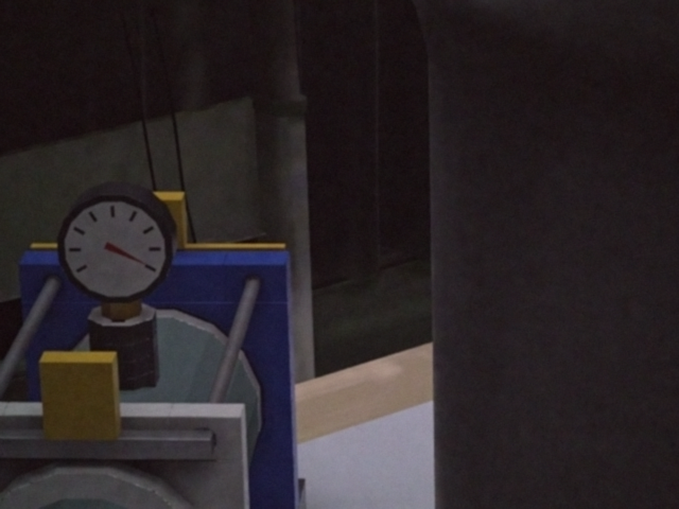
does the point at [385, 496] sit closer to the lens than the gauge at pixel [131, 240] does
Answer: no
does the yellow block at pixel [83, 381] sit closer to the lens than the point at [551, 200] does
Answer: no
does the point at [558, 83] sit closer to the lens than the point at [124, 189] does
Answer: yes
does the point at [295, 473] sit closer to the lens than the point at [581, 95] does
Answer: no
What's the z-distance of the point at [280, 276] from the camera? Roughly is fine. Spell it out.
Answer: one hundred six centimetres
